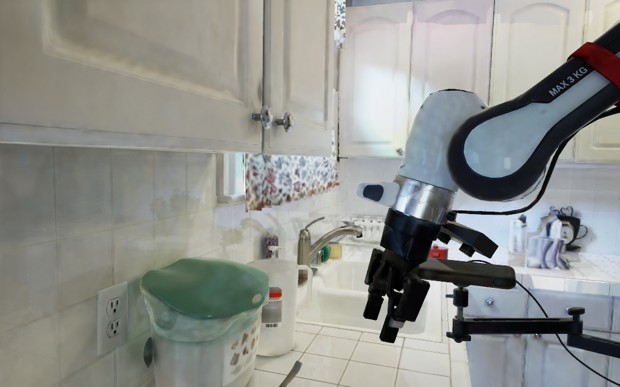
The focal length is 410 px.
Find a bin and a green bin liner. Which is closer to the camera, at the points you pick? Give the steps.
Bin: at (241, 283), depth ≈ 82.5 cm
Green bin liner: at (184, 323), depth ≈ 68.3 cm
Depths: 68.3 < 82.5
Answer: green bin liner
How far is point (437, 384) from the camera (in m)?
0.86
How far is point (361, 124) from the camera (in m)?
2.20
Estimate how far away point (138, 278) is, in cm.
79.4
